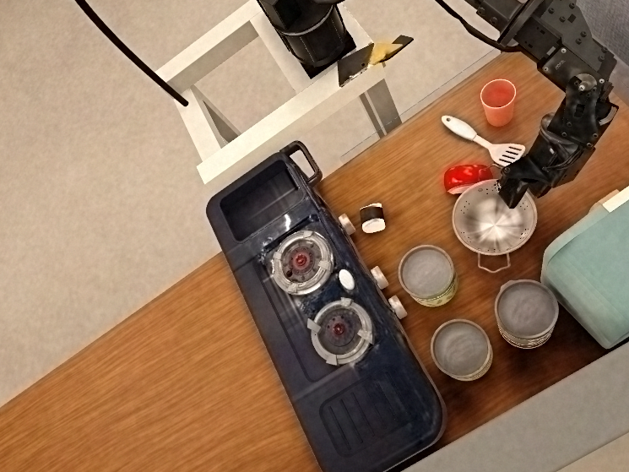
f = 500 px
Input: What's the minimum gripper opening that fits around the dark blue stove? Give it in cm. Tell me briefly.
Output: 17.4 centimeters or so.
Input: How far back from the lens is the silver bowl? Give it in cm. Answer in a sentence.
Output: It's 62.0 centimeters away.
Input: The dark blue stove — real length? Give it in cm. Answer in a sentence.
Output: That's around 44.4 centimeters.
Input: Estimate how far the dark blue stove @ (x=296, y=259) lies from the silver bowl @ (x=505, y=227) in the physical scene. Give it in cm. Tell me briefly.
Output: Just about 26.5 centimeters.
